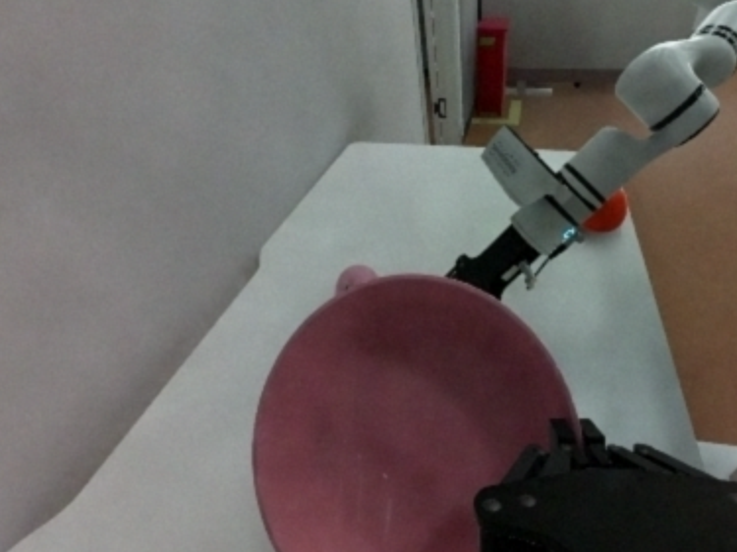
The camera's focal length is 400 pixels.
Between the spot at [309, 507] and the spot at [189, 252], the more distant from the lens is the spot at [189, 252].
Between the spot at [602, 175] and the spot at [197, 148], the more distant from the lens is the spot at [197, 148].
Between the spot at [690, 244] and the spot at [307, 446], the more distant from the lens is the spot at [690, 244].
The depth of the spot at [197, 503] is 44 cm.
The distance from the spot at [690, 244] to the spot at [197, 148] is 184 cm.
